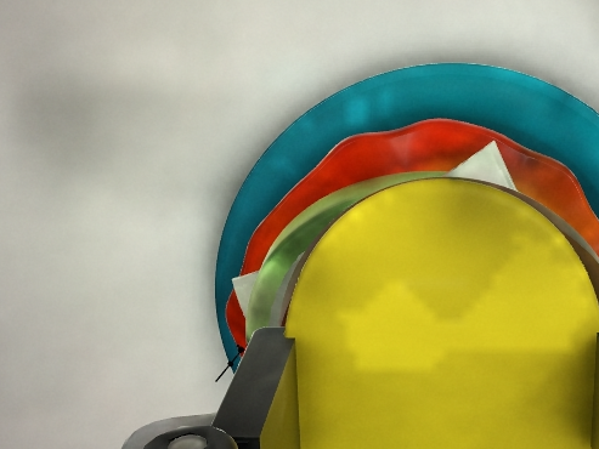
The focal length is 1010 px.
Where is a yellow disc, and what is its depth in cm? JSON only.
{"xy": [493, 356], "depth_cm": 16.6}
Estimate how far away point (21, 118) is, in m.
0.221
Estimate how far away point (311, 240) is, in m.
0.187
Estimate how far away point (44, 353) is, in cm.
23.4
